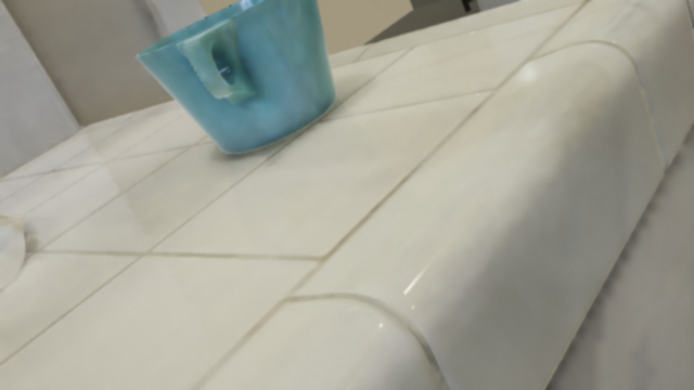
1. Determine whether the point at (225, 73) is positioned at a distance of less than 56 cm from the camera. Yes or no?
Yes.
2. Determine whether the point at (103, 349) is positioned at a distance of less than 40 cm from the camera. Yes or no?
Yes.
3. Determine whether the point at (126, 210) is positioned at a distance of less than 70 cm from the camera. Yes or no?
Yes.
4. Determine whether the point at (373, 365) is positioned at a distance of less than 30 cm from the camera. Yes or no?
Yes.
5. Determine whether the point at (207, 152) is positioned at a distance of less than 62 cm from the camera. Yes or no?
Yes.
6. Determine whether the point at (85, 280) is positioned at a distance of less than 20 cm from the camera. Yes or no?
No.
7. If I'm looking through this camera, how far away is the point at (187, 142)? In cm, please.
43 cm.
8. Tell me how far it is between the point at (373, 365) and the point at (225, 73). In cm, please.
19 cm.
